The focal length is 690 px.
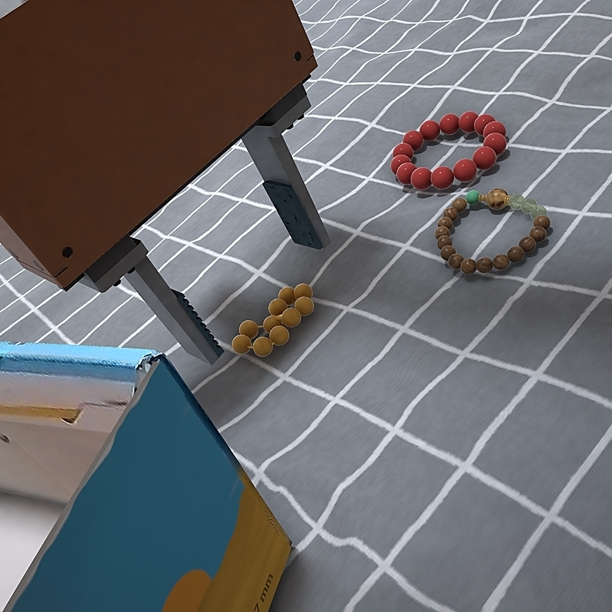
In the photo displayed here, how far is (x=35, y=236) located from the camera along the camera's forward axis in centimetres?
25.2

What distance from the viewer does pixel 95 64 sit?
25.2cm

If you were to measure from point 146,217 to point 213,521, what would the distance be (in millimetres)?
130

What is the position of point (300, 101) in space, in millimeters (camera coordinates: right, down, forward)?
(-3, -96, 323)

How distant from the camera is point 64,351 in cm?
21.6

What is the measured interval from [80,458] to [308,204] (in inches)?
6.43

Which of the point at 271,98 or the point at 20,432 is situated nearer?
the point at 20,432

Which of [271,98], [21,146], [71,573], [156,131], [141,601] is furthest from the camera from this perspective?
[271,98]

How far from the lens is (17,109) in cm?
23.7

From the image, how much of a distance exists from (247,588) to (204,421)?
71 millimetres

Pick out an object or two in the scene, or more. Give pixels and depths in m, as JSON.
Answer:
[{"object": "yellow bead bracelet", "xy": [281, 334], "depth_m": 0.359}, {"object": "brown bead bracelet", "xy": [473, 198], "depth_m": 0.375}, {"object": "red bead bracelet", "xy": [407, 170], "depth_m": 0.416}]

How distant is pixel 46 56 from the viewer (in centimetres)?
24.0

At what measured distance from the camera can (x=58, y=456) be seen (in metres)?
0.285

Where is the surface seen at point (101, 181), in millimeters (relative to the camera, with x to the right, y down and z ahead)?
(-79, -48, 264)

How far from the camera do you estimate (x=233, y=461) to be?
9.32 inches

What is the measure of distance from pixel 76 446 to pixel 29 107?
129 mm

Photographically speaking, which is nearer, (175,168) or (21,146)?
(21,146)

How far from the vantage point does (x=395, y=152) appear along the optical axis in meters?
0.439
